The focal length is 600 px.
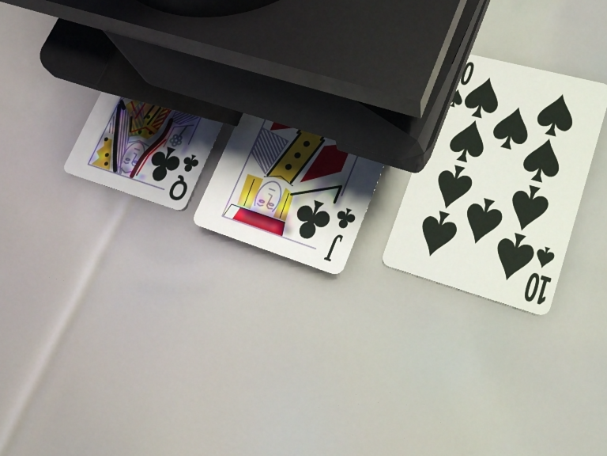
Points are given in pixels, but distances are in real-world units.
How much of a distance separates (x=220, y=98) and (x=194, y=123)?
10.6 centimetres

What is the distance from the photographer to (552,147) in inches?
8.00

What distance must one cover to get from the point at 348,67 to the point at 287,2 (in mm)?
18

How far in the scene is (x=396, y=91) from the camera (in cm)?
9.8

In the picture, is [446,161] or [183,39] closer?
[183,39]

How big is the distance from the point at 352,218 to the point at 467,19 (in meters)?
0.085

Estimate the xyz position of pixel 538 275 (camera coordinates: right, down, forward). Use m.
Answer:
(0.077, 0.015, 0.192)

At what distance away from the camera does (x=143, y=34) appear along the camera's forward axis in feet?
0.380

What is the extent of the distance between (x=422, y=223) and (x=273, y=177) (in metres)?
0.054

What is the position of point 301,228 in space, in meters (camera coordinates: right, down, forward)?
(-0.001, 0.000, 0.200)

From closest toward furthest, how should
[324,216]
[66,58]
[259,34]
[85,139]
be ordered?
[259,34] → [66,58] → [324,216] → [85,139]

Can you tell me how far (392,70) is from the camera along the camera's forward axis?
0.326ft

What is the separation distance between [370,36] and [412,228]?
11.1 cm

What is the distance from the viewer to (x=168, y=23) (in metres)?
0.112

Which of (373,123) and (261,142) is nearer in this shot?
(373,123)

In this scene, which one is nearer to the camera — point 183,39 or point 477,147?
point 183,39

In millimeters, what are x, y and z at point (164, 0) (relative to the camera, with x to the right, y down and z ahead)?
(-25, -41, 108)

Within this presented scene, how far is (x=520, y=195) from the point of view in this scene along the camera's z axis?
0.201 metres

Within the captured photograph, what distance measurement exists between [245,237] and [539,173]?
4.06 inches

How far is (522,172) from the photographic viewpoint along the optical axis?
203mm

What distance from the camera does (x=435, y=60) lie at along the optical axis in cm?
9.8

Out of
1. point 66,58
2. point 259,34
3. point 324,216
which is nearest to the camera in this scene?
point 259,34

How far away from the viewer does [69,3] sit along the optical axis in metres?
0.118
